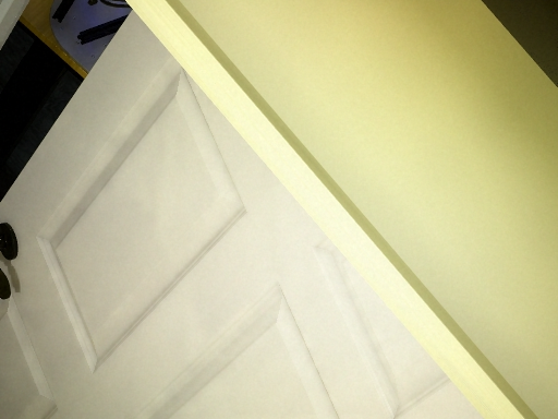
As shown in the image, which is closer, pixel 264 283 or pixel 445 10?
pixel 445 10

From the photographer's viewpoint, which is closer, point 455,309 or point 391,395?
point 455,309

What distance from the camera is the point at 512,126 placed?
5.369ft

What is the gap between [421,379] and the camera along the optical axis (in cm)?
214.6

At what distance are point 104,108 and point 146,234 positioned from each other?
7.81 inches

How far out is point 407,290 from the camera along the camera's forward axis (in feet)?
6.028

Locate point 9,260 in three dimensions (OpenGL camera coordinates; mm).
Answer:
(-458, -86, -3024)

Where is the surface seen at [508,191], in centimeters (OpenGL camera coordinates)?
(21.7, 1.7, -168.4)

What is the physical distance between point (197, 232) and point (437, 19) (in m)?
0.935

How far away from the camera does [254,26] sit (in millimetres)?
1802

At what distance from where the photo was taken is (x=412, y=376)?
2.156 meters

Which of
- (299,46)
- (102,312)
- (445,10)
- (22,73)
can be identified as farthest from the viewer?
(22,73)

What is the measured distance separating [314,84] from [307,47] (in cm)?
4.2

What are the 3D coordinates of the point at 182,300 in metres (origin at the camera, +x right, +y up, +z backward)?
(-0.139, -0.131, -2.570)

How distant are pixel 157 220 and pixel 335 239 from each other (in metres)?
0.735

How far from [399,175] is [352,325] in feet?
1.623

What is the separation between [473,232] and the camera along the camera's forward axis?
1746 millimetres

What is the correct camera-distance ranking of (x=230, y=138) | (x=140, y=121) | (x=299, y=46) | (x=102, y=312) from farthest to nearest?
(x=102, y=312) > (x=140, y=121) > (x=230, y=138) > (x=299, y=46)

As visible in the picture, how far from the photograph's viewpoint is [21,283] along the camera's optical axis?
9.910ft

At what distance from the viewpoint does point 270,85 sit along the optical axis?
1832 millimetres

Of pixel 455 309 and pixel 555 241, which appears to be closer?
pixel 555 241

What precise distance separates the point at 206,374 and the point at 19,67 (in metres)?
1.273

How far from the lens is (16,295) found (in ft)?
9.993
